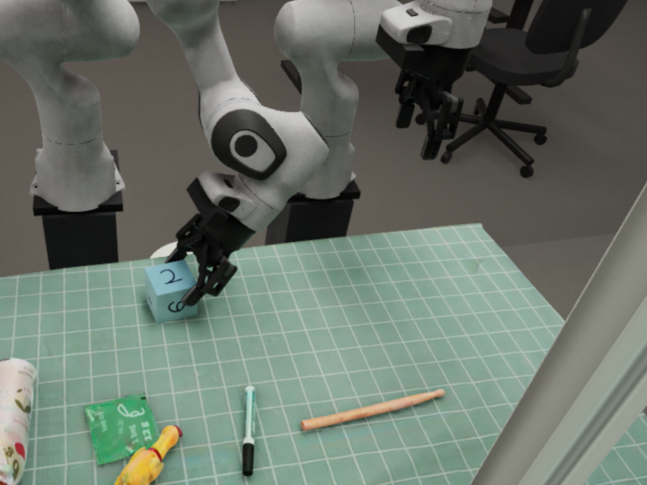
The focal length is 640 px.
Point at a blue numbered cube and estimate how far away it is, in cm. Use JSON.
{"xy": [172, 281], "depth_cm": 102.8}
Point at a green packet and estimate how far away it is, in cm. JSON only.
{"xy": [133, 416], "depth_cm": 89.6}
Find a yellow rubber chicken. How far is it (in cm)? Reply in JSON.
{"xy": [135, 480], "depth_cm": 79.6}
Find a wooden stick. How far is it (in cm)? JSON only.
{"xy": [416, 397], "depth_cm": 95.5}
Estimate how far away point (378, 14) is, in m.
1.132
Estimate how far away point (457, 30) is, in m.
0.803
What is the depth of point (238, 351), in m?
1.015
